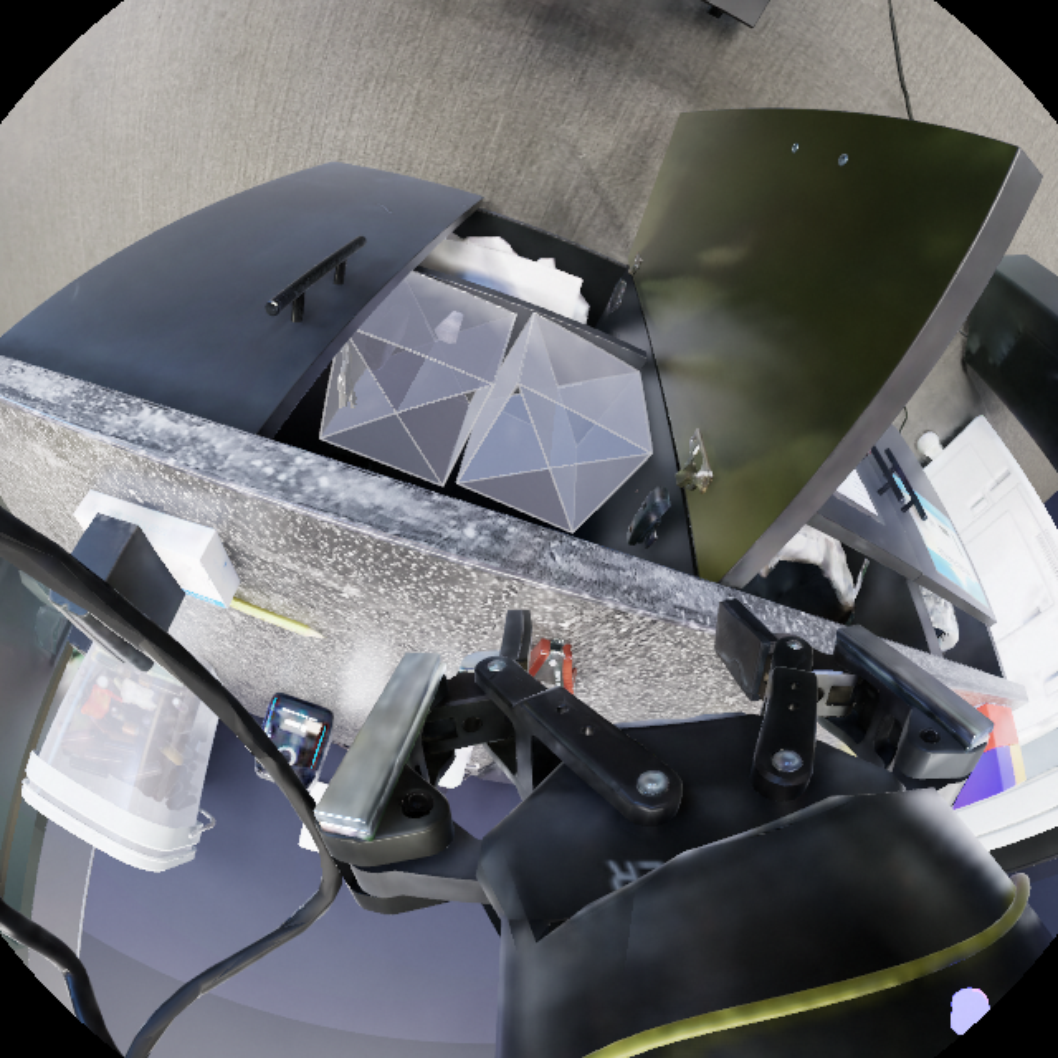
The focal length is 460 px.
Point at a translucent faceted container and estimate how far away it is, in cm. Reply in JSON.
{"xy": [564, 422], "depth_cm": 50.2}
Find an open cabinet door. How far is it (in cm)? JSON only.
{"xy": [850, 248], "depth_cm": 16.8}
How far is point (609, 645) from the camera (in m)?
0.258
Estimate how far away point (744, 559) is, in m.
0.248
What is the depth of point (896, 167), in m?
0.122
